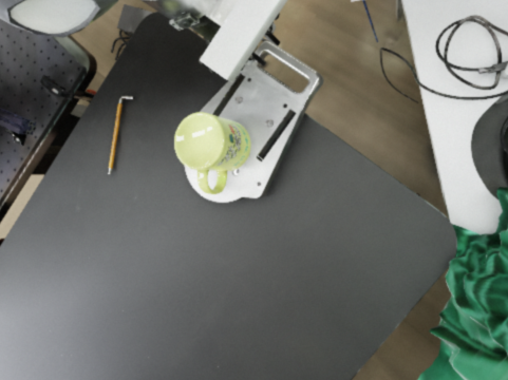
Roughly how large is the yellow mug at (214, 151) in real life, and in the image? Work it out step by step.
Real size ≈ 11.5 cm
Endpoints: (179, 124), (235, 168)
Size in pixels = sqrt((235 - 179)^2 + (168 - 124)^2) = 71 px
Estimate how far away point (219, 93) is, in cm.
61.4
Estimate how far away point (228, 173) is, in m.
0.593
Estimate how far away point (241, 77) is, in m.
0.614
